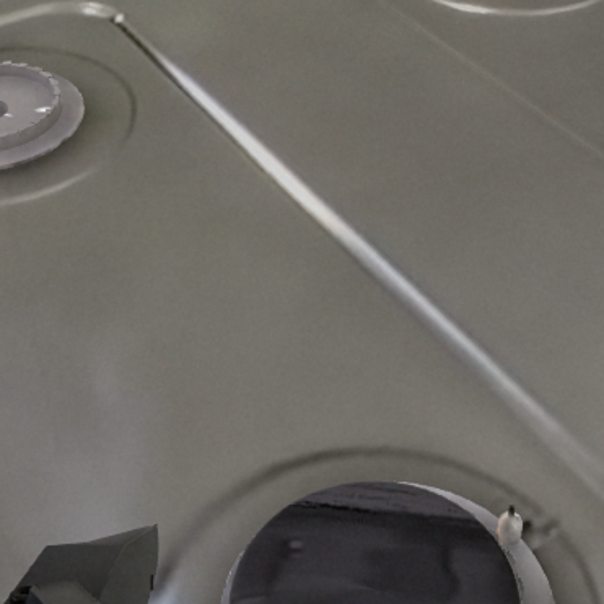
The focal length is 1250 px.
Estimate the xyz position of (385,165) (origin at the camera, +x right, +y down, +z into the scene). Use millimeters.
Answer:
(30, -50, 450)

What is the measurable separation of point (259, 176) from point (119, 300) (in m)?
0.079

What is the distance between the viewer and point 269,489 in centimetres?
34.9

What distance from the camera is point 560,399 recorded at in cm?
36.2

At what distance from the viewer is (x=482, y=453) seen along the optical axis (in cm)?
35.4

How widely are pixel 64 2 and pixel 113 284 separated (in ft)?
0.625

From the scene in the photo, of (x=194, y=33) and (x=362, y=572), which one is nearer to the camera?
(x=362, y=572)

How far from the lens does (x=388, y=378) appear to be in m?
0.377

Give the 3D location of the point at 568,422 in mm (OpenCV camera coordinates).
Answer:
(76, 34, 356)

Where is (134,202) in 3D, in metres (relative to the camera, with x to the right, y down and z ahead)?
(-0.060, -0.035, 0.445)

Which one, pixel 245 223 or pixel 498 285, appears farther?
pixel 245 223

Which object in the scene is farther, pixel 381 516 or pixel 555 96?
pixel 555 96

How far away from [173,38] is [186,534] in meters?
0.254

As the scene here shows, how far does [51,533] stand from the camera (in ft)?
1.108

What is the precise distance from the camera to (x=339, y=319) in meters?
0.396

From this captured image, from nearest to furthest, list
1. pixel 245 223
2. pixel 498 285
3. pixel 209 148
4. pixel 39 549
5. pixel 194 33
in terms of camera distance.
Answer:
pixel 39 549
pixel 498 285
pixel 245 223
pixel 209 148
pixel 194 33

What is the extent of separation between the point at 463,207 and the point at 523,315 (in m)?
0.057

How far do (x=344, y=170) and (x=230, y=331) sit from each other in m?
0.087

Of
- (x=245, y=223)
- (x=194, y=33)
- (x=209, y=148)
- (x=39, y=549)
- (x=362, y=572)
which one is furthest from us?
(x=194, y=33)

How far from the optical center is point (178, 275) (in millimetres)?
414

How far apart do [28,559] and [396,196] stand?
180 mm

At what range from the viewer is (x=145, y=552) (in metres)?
0.212

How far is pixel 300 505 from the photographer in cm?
32.1
